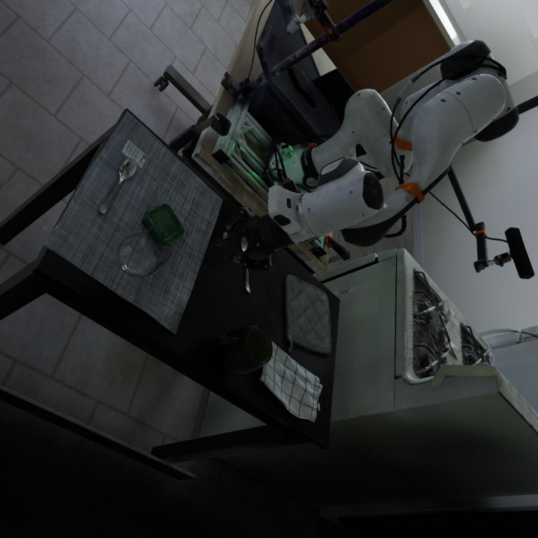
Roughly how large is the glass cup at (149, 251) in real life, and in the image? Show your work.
Real size ≈ 11.3 cm
Edges: (118, 262), (172, 244)
Size in pixels = √((172 − 118)² + (262 − 244)²) = 57 px
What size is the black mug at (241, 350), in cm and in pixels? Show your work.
Real size ≈ 12.9 cm
Edges: (219, 362), (269, 336)
Size in pixels = √((269 − 219)² + (362 − 336)²) = 56 px
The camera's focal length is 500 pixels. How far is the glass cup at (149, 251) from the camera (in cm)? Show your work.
Depth = focal length × real size / size in pixels = 500 × 11.3 / 57 = 99.1 cm
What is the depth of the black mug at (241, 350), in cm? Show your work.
Depth = focal length × real size / size in pixels = 500 × 12.9 / 56 = 115.2 cm
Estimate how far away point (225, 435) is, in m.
1.598
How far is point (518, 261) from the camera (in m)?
1.460
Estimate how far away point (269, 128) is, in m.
1.629
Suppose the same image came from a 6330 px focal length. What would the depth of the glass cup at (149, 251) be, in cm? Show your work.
Depth = focal length × real size / size in pixels = 6330 × 11.3 / 57 = 1254.9 cm
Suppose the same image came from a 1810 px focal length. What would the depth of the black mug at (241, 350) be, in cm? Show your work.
Depth = focal length × real size / size in pixels = 1810 × 12.9 / 56 = 416.9 cm
